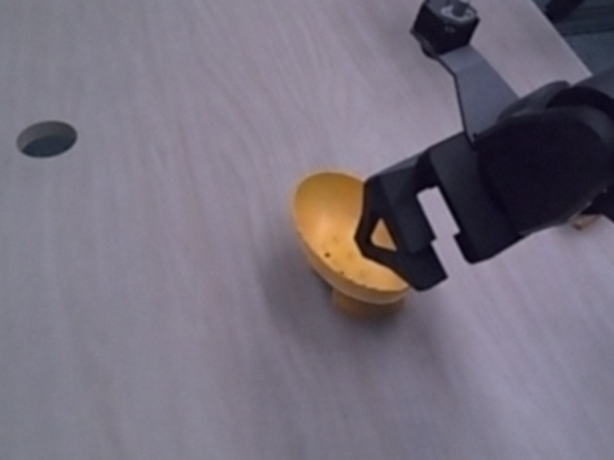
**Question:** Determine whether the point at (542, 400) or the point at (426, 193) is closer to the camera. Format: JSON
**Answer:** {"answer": "point at (542, 400)"}

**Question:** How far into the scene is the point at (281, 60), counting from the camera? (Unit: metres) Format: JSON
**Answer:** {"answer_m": 0.870}

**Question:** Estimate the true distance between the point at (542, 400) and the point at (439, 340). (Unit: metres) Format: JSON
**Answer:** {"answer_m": 0.081}

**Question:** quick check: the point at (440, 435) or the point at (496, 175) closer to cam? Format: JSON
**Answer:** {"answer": "point at (496, 175)"}

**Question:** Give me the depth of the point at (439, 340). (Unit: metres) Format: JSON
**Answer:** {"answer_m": 0.634}

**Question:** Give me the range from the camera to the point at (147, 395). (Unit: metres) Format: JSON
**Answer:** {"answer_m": 0.600}

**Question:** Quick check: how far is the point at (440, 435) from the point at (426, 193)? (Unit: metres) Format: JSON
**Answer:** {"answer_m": 0.228}

